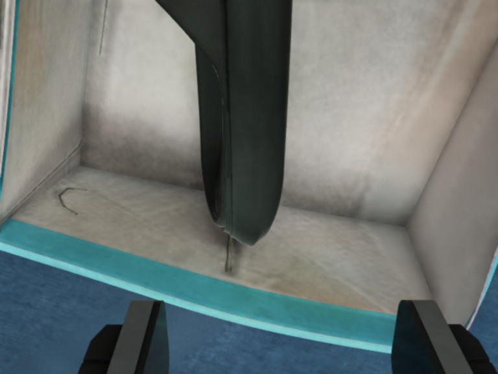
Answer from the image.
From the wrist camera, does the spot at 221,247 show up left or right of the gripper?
left
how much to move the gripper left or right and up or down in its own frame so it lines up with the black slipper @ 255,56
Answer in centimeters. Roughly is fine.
1 centimeter to the left, 5 centimeters up
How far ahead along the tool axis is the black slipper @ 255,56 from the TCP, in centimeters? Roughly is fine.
8 centimeters
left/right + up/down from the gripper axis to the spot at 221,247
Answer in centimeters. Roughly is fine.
2 centimeters left; 6 centimeters down
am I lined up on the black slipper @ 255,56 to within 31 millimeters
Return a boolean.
false
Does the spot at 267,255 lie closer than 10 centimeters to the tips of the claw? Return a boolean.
false
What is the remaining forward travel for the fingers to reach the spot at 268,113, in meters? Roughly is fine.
0.08 meters
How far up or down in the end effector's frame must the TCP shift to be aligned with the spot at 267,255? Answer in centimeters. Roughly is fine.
6 centimeters down
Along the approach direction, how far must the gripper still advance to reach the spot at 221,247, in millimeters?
125 millimeters
